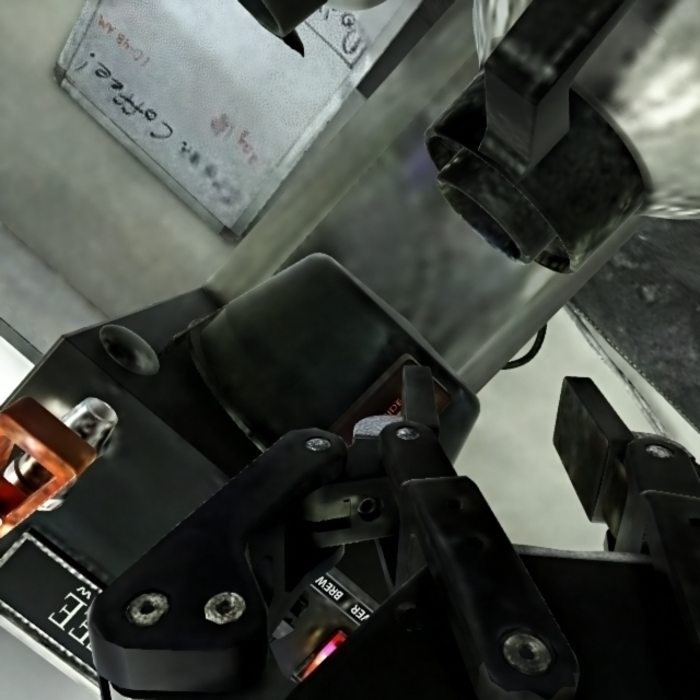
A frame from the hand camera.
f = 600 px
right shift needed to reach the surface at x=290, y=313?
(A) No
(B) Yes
(A) No
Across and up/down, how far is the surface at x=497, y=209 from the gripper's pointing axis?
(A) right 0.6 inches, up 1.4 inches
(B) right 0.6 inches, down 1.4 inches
(A) right 0.6 inches, up 1.4 inches
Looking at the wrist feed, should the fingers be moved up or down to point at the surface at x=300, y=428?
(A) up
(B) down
(B) down
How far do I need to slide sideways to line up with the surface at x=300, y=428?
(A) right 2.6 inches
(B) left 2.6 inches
(B) left 2.6 inches
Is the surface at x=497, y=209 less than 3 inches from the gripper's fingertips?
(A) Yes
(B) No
(B) No
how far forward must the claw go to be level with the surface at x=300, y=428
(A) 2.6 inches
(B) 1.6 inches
(A) 2.6 inches
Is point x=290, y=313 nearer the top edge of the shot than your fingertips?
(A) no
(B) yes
(B) yes
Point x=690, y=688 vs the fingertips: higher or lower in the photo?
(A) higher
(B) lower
(B) lower
